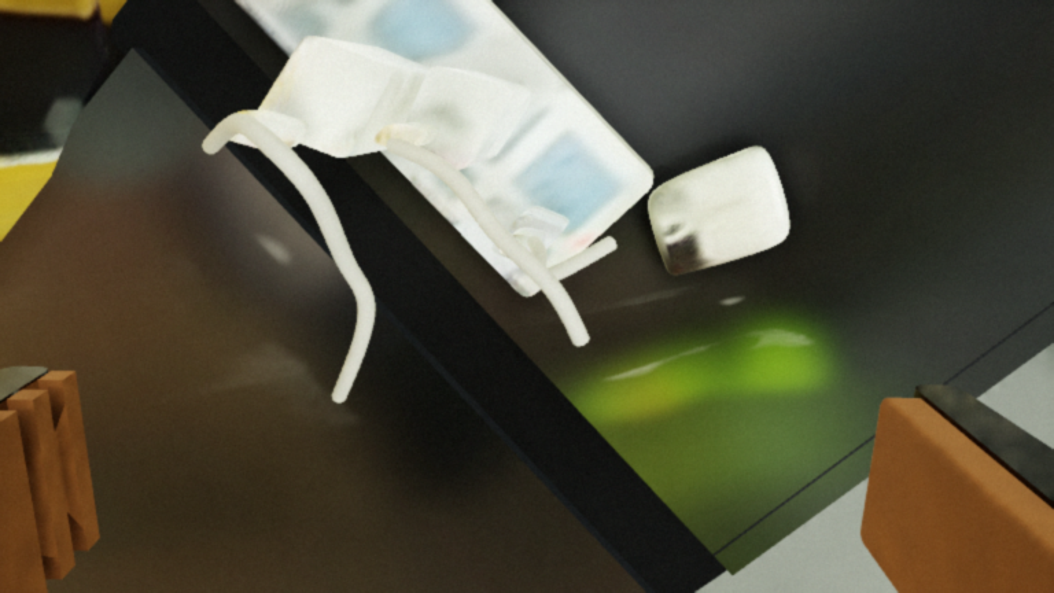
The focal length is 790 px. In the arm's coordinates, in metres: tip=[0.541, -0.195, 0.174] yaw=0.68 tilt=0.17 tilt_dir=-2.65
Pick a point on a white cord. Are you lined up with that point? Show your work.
White cord: pixel (338, 235)
Going straight down, the gripper lands at: (621, 177)
Offset right in the image ≈ -0.068 m
Offset up in the image ≈ -0.006 m
Image right, in the arm's axes = (cos(yaw), sin(yaw)) = (cos(0.68), sin(0.68)) = (0.778, 0.629)
Image up, in the arm's axes = (-sin(yaw), cos(yaw)) = (-0.629, 0.778)
Move = offset right × image right + offset up × image up = -0.068 × (0.778, 0.629) + (-0.006) × (-0.629, 0.778) = (-0.049, -0.047) m
New position = tip + move = (0.541, -0.195) + (-0.049, -0.047) = (0.492, -0.242) m
Distance to move = √((-0.049)² + (-0.047)²) = 0.068 m
Lined up (within 0.02 m)? 0.068 ≥ 0.02, so no
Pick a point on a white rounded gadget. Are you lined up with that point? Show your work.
White rounded gadget: pixel (718, 203)
Going straight down, the gripper lands at: (621, 177)
Offset right in the image ≈ 0.039 m
Offset up in the image ≈ -0.010 m
Image right, in the arm's axes = (cos(yaw), sin(yaw)) = (cos(0.68), sin(0.68)) = (0.778, 0.629)
Image up, in the arm's axes = (-sin(yaw), cos(yaw)) = (-0.629, 0.778)
Move = offset right × image right + offset up × image up = 0.039 × (0.778, 0.629) + (-0.010) × (-0.629, 0.778) = (0.037, 0.017) m
New position = tip + move = (0.541, -0.195) + (0.037, 0.017) = (0.578, -0.178) m
Distance to move = √(0.037² + 0.017²) = 0.041 m
Lined up (within 0.02 m)? 0.041 ≥ 0.02, so no
